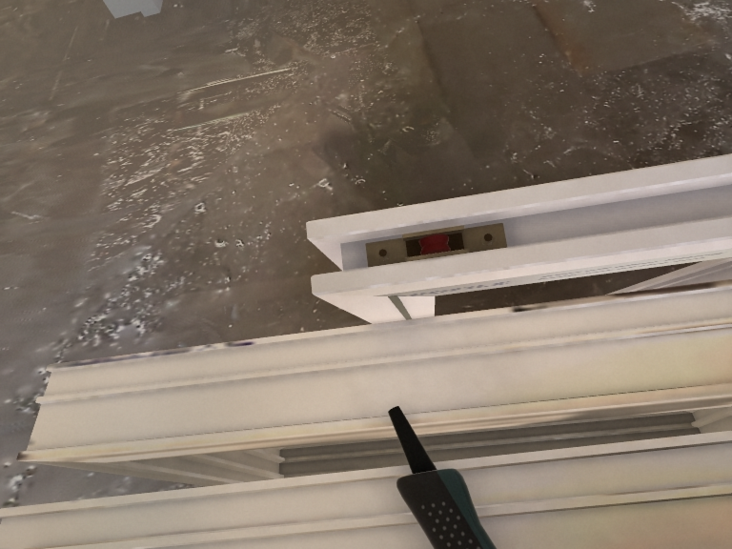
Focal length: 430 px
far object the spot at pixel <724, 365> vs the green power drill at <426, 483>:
The spot at pixel <724, 365>.
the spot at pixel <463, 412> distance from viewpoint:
0.328 meters.
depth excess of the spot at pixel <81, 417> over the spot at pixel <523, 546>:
0.106 meters.
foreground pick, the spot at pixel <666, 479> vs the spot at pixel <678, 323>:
The spot at pixel <666, 479>.
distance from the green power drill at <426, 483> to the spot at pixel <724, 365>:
0.240 meters.
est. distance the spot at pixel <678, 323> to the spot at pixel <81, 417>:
0.511 meters.
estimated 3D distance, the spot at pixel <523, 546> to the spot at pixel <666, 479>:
0.105 meters.
